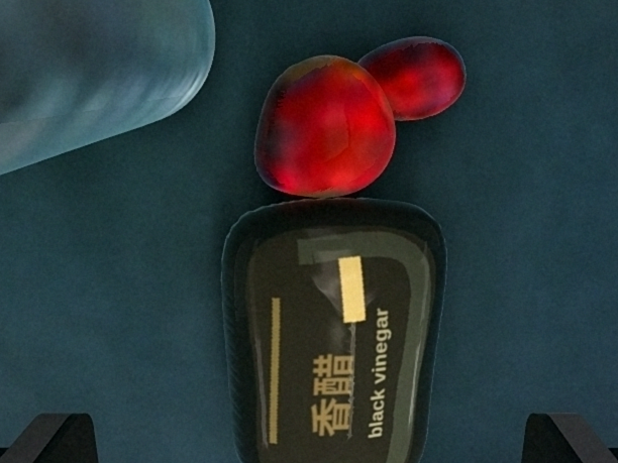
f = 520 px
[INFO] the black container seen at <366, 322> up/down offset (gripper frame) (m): 0.01 up
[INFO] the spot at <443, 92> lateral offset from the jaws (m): 0.03 right
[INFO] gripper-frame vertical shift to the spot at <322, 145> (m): 0.05 up
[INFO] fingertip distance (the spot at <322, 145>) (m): 0.06
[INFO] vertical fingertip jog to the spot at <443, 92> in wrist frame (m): 0.06 up
